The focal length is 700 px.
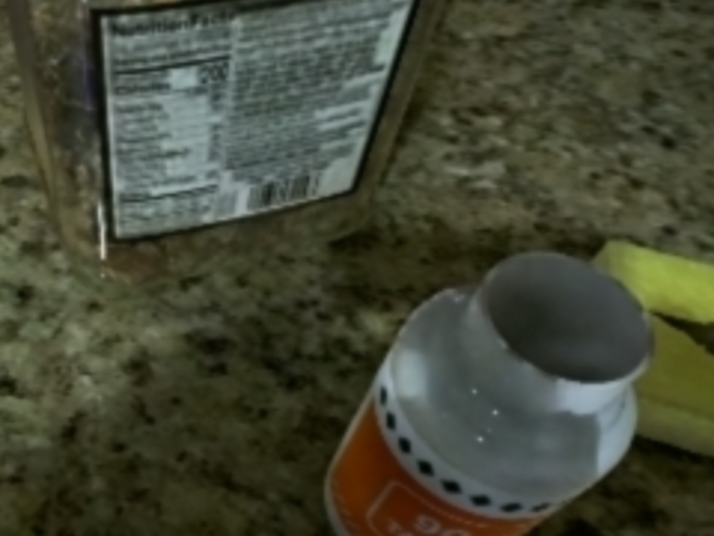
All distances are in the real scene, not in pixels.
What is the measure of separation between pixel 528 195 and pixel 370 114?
0.385 feet

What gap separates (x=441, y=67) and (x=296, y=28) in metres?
0.196

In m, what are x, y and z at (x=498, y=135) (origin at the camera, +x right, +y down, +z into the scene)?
(0.057, -0.058, 0.349)

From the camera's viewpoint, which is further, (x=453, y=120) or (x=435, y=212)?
(x=453, y=120)

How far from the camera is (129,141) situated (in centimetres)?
19.0

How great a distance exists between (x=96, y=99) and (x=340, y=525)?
13.8 cm

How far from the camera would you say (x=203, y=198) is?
0.221 m

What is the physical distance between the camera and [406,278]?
28.3 cm

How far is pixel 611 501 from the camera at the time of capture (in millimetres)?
243

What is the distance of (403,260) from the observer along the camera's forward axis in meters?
0.288

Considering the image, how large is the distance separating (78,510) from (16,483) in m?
0.022

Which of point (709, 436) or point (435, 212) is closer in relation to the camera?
point (709, 436)

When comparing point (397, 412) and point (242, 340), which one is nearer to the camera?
point (397, 412)

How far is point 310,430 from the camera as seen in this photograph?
0.231 m

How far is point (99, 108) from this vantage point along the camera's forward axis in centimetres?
17.8

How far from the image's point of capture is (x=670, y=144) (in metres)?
0.369

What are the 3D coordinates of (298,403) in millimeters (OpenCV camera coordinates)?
(-21, 46, 236)

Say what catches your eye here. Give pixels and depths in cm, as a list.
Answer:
- clear container [230,16]: 17.6 cm
- white bottle [539,400]: 14.1 cm
